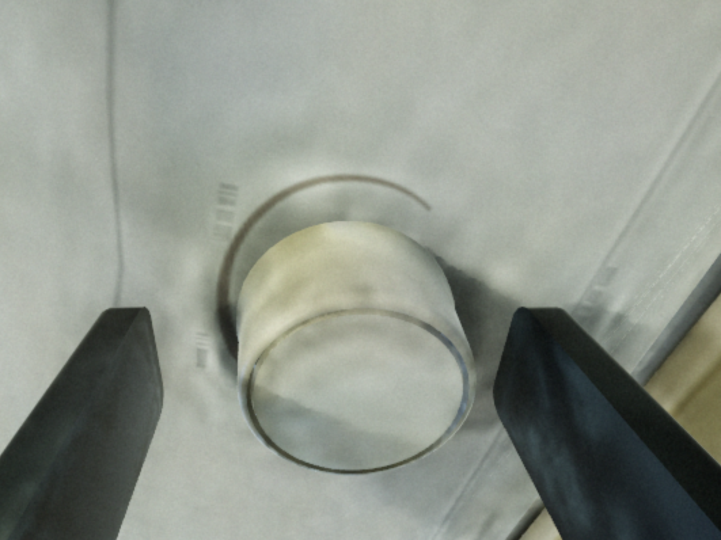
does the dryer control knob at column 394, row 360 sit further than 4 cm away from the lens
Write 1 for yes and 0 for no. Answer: 1
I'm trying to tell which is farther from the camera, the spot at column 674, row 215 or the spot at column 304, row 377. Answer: The spot at column 674, row 215
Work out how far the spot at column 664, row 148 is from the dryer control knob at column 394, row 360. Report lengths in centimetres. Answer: 5.4 cm
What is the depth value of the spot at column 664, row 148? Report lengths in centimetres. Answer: 7.4 cm
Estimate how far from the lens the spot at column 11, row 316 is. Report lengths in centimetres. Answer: 7.1 cm
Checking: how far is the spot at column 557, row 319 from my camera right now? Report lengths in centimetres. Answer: 6.6 cm
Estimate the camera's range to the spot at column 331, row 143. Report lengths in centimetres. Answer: 6.5 cm
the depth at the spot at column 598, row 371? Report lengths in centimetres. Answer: 5.7 cm
